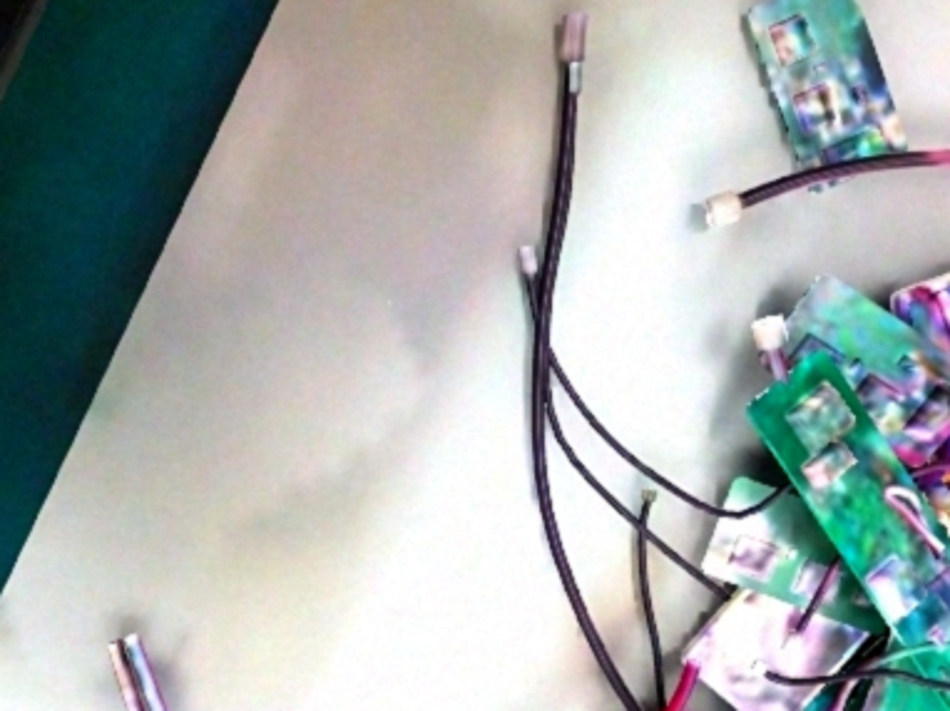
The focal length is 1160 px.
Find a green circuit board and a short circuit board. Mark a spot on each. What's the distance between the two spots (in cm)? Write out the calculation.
Green circuit board: at (869, 476), depth ≈ 18.4 cm
Short circuit board: at (821, 103), depth ≈ 18.9 cm
Difference in the image plane ≈ 6.1 cm
Depth difference = 18.9 − 18.4 = 0.5 cm
Distance = √(difference in the image plane² + depth difference²) = √(6.1² + 0.5²) = 6.1 cm
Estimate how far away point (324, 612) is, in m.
0.203
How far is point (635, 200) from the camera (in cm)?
19.5
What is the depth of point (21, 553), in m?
0.202
